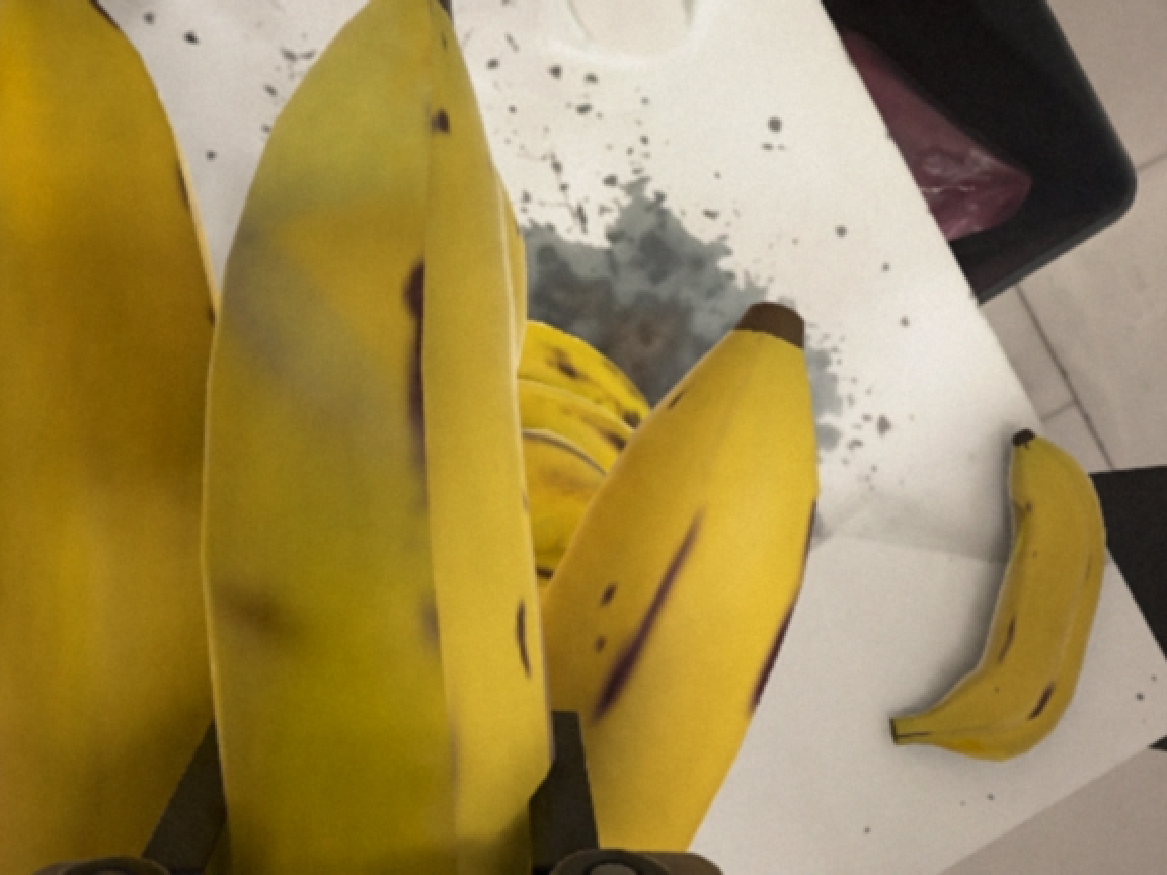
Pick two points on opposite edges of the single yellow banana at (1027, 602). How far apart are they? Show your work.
Real size ~ 12.7 cm
Opposite edges: (962, 753), (1084, 470)
Size in the image = sqrt((1084 - 962)**2 + (753 - 470)**2) = 308 px
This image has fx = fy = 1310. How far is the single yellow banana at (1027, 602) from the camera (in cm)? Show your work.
Depth = focal length * real size / size in the image = 1310 * 12.7 / 308 = 54.0 cm
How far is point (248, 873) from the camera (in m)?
0.130
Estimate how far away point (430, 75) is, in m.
0.139
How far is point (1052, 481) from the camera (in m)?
0.538
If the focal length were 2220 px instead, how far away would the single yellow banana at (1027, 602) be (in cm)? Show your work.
Depth = focal length * real size / size in the image = 2220 * 12.7 / 308 = 91.5 cm
